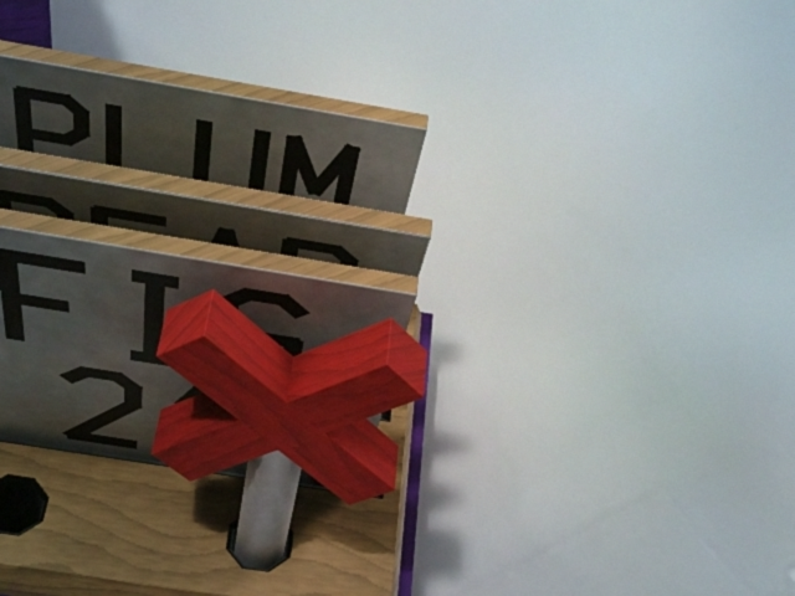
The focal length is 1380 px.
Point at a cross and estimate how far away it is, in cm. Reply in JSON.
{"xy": [275, 414], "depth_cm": 28.5}
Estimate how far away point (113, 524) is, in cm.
33.3
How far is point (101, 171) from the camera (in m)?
0.290
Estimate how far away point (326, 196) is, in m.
0.334
